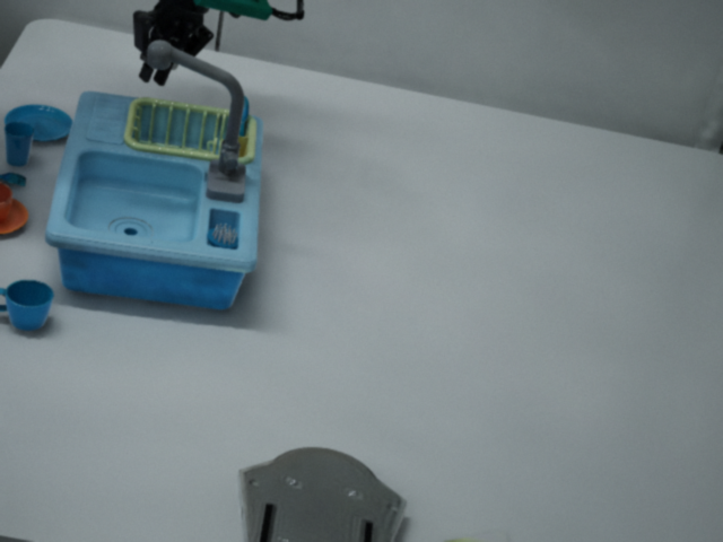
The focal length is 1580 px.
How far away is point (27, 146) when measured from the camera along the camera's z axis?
2.24 metres

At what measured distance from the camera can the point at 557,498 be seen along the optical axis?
1873 mm

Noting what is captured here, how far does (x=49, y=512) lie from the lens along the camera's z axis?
67.00 inches

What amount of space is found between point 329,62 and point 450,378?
2.694 ft

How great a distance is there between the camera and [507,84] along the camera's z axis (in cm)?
266.0

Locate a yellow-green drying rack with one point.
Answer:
(203, 154)

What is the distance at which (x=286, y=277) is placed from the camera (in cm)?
215.1

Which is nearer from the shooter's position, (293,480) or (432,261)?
(293,480)

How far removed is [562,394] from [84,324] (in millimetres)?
619

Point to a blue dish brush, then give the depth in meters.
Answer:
[224, 235], 2.018 meters

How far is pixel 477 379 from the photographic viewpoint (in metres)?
2.04

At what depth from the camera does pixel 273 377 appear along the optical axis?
6.446 ft

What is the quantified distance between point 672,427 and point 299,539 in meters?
0.58

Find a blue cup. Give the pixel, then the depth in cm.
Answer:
[23,134], 226.4 cm

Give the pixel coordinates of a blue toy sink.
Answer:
(177, 188)

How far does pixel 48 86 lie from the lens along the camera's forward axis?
8.087 feet

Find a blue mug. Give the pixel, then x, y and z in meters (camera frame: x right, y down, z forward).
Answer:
(28, 308), at (-0.405, 0.046, 1.922)

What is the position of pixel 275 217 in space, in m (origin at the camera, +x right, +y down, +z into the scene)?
(-0.124, -0.077, 2.271)

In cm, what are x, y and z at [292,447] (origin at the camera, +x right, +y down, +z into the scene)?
(-8.2, 20.9, 186.1)

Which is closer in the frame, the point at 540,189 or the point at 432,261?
the point at 432,261

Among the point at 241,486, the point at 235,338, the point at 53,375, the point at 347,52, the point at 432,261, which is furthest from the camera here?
the point at 347,52

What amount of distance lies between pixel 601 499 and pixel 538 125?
0.93 metres
